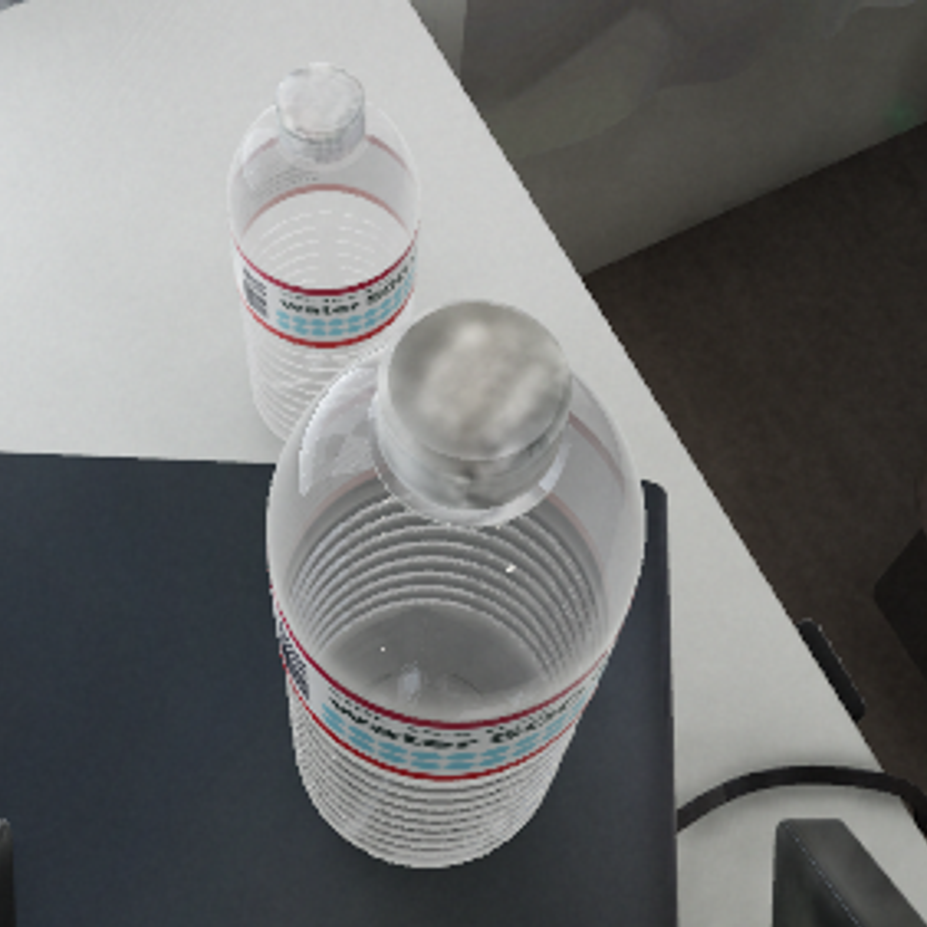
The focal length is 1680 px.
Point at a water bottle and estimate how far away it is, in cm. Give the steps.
Location: (438, 734)
Opposite edges: (269, 584), (617, 634)
Span in pixels = √((617 − 269)² + (634 − 584)²) = 352 px
Real span ≈ 5.6 cm
Depth = focal length × real span / span in pixels = 1680 × 5.6 / 352 = 26.7 cm
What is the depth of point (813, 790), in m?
0.615
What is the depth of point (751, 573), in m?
0.650
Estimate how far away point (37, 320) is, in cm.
69.5
